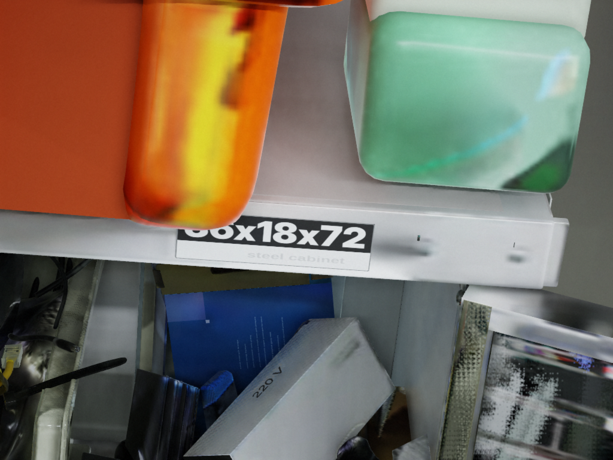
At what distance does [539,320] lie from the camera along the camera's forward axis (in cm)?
78.2

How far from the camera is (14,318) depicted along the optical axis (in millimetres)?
1174

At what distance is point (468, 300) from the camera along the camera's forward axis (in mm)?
791

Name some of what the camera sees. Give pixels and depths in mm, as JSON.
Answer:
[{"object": "yellow cable", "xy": [15, 350], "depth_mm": 1140}]

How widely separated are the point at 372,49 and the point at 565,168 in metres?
0.102

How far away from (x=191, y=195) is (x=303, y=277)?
499 millimetres

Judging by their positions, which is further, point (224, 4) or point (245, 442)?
point (245, 442)

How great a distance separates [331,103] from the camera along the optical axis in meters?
0.881

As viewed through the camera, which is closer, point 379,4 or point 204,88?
point 204,88

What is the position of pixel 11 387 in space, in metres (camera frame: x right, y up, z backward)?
(-0.195, -0.104, -1.145)

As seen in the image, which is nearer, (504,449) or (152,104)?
(152,104)

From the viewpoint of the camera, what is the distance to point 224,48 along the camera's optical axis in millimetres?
678

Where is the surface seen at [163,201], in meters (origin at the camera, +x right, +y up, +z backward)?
(-0.059, 0.012, -0.713)

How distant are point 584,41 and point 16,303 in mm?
540

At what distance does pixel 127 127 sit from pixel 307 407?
461 mm

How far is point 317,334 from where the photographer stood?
1.185 metres

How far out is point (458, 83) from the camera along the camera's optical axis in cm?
75.0

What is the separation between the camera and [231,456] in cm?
109.1
